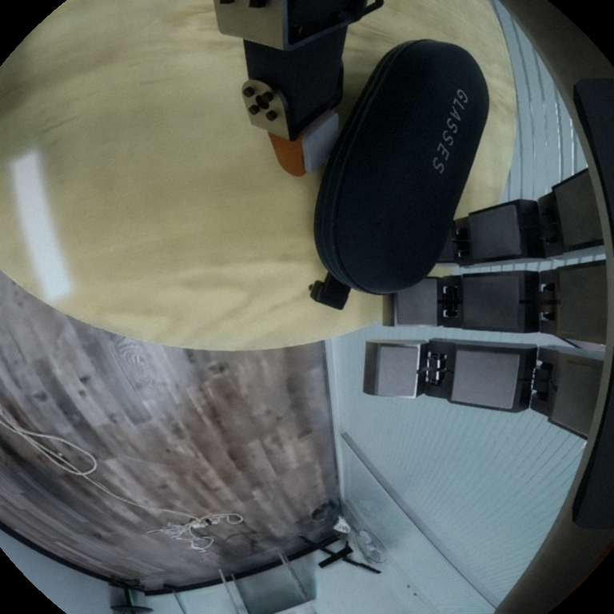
Taking depth into account, the surface at (466, 293) and the black glasses case @ (388, 197) are 2.9 inches apart.
Taking depth into account, the surface at (389, 165) and the surface at (321, 228) are 1.5 inches apart.
Taking depth into account, the surface at (372, 157) and the surface at (582, 238) are 3.6 inches apart.
Taking depth into account, the surface at (416, 353) and the surface at (440, 149) are 3.9 inches apart.
